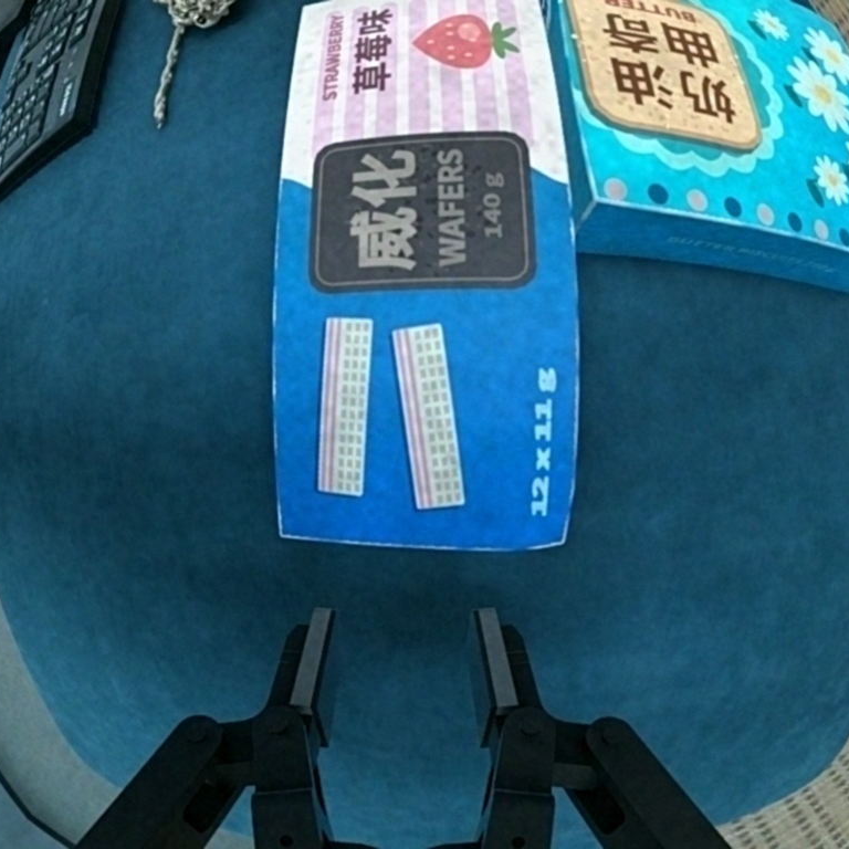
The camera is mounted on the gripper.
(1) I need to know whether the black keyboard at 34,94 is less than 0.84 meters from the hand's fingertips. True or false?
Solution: true
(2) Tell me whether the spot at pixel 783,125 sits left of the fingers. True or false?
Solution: false
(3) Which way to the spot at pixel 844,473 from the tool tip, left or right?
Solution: right
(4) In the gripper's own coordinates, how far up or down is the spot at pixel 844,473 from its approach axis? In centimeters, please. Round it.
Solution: 3 centimeters up
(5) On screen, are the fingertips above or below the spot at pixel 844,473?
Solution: below
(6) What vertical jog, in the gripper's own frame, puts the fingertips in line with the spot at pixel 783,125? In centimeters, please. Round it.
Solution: 17 centimeters up
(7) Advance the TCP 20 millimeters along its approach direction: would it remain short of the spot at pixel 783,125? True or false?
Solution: true
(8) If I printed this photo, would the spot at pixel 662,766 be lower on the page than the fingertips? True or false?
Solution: true
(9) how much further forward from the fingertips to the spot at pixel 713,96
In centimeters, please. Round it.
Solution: 5 centimeters
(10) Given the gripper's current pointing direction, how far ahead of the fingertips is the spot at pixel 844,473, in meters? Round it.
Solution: 0.04 meters
